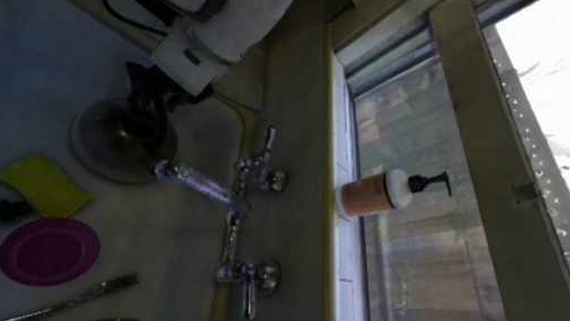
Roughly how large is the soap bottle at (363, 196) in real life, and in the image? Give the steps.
True span ≈ 12.4 cm
Edge pixels: (336, 204), (408, 185)
Span in the image = √((408 − 336)² + (204 − 185)²) = 74 px
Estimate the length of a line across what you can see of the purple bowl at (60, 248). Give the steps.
True span ≈ 12.0 cm
Edge pixels: (48, 218), (48, 285)
Span in the image = 285 − 218 = 67 px
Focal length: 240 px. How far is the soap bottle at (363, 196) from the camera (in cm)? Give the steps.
Distance from the camera = focal length × true span / span in the image = 240 × 12.4 / 74 = 40.2 cm
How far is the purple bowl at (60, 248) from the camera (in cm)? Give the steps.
Distance from the camera = focal length × true span / span in the image = 240 × 12.0 / 67 = 43.0 cm
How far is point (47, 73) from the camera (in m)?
0.504
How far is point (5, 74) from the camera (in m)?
0.455
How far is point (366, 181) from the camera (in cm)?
40.1
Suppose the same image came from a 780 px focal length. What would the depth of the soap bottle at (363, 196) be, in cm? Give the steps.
Distance from the camera = focal length × true span / span in the image = 780 × 12.4 / 74 = 130.7 cm
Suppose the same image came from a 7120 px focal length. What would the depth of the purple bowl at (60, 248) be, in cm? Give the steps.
Distance from the camera = focal length × true span / span in the image = 7120 × 12.0 / 67 = 1275.2 cm
